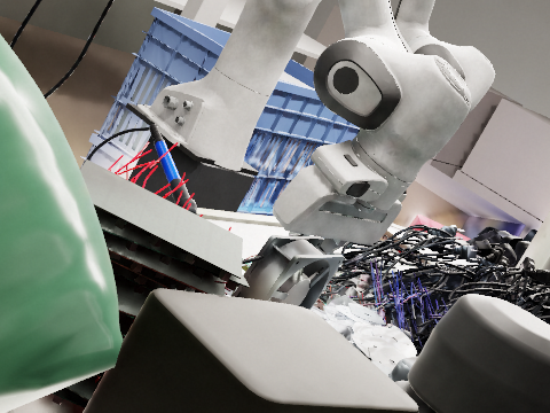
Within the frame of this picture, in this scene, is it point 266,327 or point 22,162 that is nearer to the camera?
point 22,162

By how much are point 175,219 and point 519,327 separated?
0.31 metres

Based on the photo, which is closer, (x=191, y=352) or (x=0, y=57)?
(x=0, y=57)

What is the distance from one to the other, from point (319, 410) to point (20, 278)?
0.29 meters

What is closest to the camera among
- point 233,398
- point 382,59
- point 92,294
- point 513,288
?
point 92,294

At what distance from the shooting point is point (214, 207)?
2095 millimetres

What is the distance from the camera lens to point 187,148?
6.649 feet

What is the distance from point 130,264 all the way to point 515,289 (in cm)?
77.8

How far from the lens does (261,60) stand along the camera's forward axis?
2.02 meters

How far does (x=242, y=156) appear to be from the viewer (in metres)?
2.09

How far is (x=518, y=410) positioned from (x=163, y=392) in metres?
0.33

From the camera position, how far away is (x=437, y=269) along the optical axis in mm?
1588

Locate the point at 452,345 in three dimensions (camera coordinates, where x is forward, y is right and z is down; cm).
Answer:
(103.7, 15.2, 12.0)

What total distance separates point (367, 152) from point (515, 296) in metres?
0.32

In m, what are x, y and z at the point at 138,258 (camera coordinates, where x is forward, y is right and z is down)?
(0.958, -0.110, 0.042)

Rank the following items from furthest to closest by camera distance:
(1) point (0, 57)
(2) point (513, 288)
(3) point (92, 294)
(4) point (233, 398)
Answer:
(2) point (513, 288) → (4) point (233, 398) → (1) point (0, 57) → (3) point (92, 294)

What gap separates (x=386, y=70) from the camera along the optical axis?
1386mm

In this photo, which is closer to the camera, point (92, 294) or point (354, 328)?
point (92, 294)

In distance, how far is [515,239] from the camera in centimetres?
259.0

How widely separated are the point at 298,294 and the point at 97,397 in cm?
45.1

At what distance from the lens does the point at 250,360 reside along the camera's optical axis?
0.86 m

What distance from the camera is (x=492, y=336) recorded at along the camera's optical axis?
1.02 metres

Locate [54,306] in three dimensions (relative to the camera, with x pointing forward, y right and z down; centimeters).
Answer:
(65.5, -12.1, 5.5)
